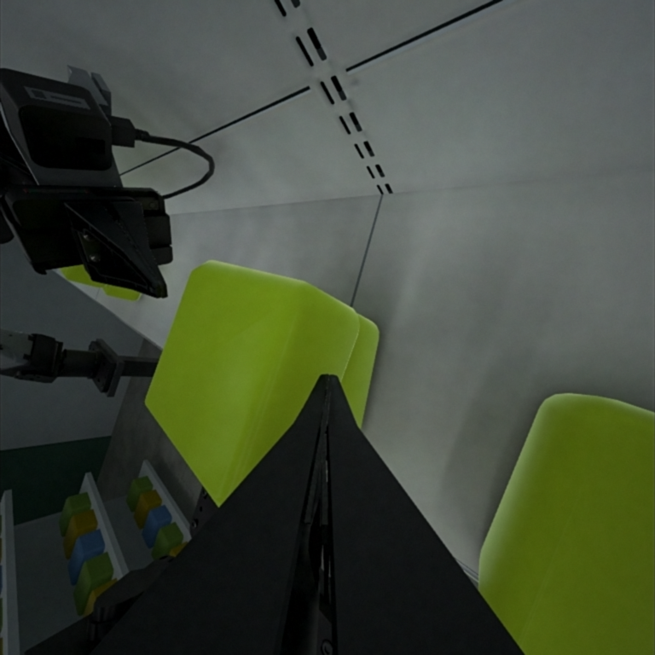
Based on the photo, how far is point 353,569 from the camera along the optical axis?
0.032 meters

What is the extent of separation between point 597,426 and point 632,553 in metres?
0.042

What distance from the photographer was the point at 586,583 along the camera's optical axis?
9.0 cm

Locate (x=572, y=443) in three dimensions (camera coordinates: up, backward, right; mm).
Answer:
(-49, -102, 104)

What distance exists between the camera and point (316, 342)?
4.74 inches

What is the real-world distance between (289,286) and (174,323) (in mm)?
102

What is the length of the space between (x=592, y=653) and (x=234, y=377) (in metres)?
0.173

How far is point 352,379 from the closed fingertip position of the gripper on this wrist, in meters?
0.086

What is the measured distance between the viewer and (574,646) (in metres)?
0.088

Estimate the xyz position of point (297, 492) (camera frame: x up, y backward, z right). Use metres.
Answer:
(-0.030, -0.043, -0.005)

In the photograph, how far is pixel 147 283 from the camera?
186mm

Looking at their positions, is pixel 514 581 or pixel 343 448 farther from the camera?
pixel 514 581

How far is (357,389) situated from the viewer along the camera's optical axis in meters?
0.190

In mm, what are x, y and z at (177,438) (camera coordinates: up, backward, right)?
(-64, -139, -87)

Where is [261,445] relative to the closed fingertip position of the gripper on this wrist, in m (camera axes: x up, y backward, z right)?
(-0.031, -0.016, -0.031)

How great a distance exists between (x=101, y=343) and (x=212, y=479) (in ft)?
2.429

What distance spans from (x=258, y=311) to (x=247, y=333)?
0.013m

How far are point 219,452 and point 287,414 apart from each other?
38 millimetres

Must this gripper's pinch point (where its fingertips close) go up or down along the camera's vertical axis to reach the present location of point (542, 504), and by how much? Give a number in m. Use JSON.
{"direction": "down", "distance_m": 0.051}

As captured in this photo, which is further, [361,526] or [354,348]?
[354,348]

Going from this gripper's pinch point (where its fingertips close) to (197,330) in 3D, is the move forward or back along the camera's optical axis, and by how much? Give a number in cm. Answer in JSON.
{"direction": "forward", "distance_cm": 5.3}

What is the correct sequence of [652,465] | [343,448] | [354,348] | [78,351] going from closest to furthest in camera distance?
[343,448], [652,465], [354,348], [78,351]

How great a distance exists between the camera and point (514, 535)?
108 mm

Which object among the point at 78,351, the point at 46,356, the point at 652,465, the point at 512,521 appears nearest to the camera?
the point at 652,465

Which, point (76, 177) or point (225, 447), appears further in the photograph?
point (76, 177)

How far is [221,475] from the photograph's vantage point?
0.114 meters

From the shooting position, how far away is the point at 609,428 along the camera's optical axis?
3.71 inches
